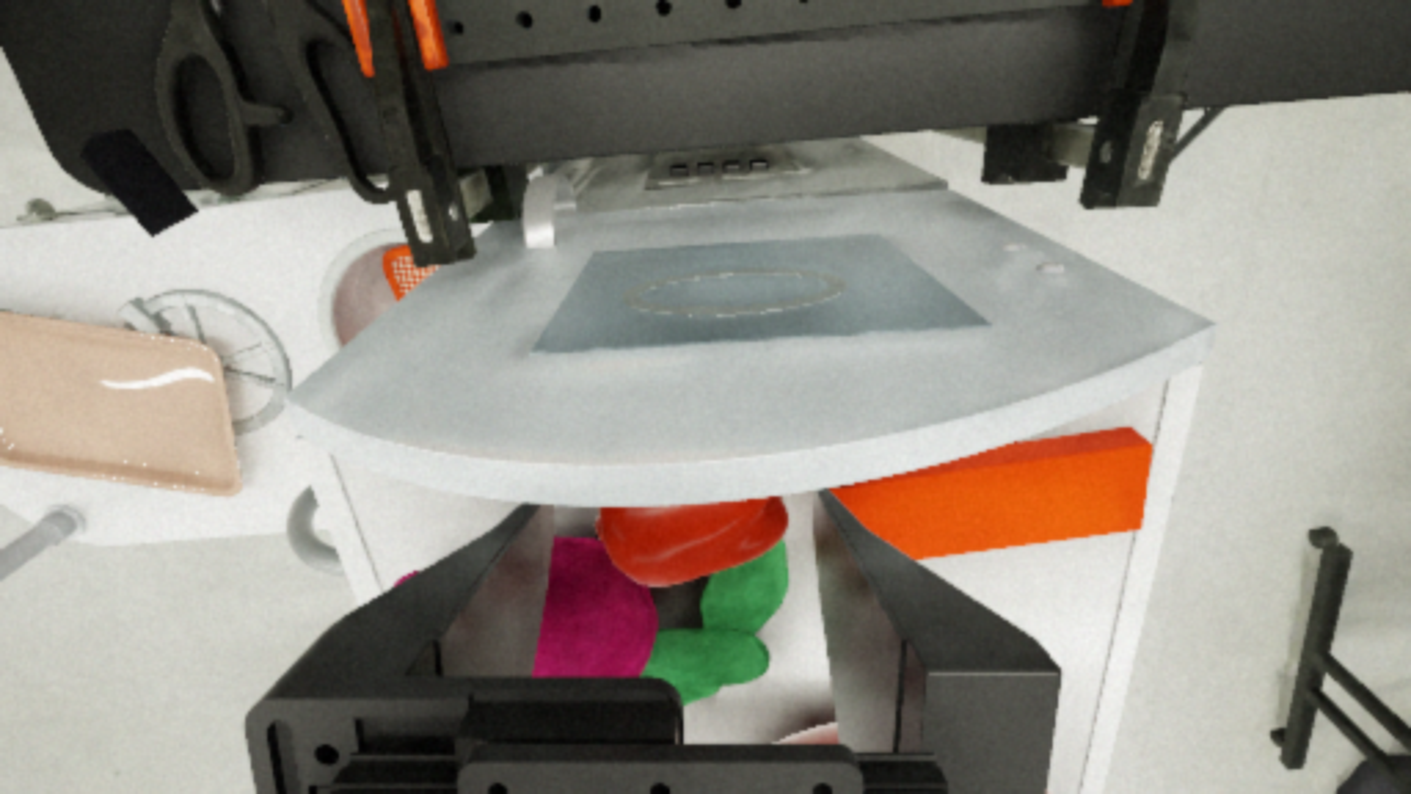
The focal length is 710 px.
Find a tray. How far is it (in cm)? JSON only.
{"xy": [114, 379], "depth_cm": 58.0}
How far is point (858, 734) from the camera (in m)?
0.138
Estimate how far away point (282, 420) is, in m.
0.614
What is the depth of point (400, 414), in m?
0.170
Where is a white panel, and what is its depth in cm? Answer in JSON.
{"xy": [596, 310], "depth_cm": 23.0}
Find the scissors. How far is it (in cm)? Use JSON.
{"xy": [210, 42], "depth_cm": 26.3}
